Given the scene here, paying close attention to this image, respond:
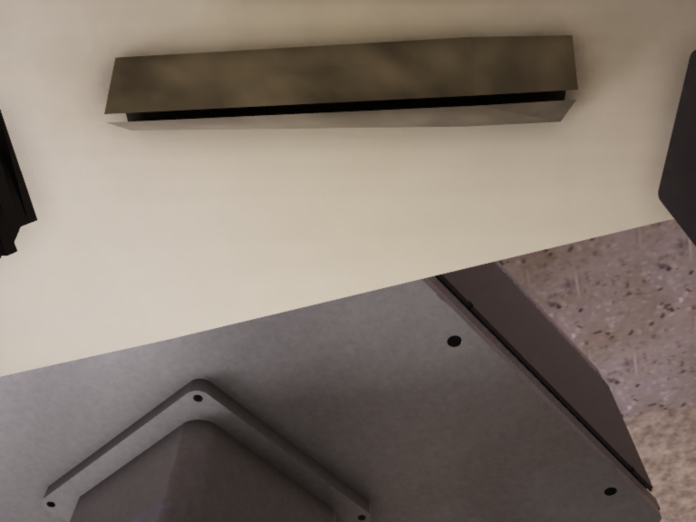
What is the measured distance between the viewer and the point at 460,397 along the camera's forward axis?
0.491m

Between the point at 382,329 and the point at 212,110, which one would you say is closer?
the point at 212,110

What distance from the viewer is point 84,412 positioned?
0.502 m

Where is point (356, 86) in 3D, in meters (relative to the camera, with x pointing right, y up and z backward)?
(0.001, 0.024, -0.095)

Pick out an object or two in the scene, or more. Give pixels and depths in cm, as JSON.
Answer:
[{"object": "long thin bar", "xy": [439, 73], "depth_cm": 9.6}]

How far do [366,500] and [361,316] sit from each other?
0.593ft

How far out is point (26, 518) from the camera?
0.569 metres

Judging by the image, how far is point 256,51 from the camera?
9.8 centimetres

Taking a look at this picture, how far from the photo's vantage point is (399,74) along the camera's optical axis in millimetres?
96

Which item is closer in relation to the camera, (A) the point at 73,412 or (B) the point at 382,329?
(B) the point at 382,329

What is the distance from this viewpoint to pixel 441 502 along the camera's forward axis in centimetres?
55.4

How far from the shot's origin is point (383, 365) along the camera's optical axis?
1.560ft

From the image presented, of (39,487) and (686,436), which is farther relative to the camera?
(686,436)

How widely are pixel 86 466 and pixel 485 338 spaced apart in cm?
30.6

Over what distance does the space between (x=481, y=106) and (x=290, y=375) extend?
0.402 meters

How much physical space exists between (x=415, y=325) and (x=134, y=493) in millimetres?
220

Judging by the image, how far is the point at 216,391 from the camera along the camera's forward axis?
48.3 cm

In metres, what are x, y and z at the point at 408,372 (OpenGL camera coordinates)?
(0.041, -0.076, -0.479)
